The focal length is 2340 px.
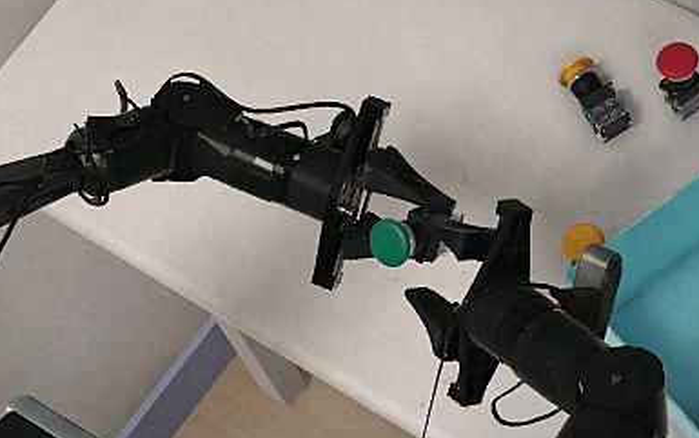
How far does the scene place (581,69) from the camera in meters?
2.155

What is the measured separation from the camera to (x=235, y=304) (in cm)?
216.6

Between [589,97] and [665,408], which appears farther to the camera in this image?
[589,97]

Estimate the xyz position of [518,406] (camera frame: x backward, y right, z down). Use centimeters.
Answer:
(-204.3, 14.7, 16.3)

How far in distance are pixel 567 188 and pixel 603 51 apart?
148 millimetres

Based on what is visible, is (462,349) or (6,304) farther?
(6,304)

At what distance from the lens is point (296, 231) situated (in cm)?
218.7

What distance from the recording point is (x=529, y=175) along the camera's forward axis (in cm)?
215.3

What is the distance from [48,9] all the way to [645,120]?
64.9cm

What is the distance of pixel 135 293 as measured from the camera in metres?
2.776

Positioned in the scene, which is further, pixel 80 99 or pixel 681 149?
pixel 80 99

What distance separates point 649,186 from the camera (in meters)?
2.115

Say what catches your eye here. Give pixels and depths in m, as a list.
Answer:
- yellow button [614,120]: 2.127 m

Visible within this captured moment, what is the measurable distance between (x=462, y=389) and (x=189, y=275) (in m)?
0.520

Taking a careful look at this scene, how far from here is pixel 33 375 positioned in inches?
105.63

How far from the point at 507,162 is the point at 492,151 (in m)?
0.019

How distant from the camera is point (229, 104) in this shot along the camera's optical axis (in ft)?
6.131

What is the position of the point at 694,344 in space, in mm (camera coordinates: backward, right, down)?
(-2024, 298, 108)
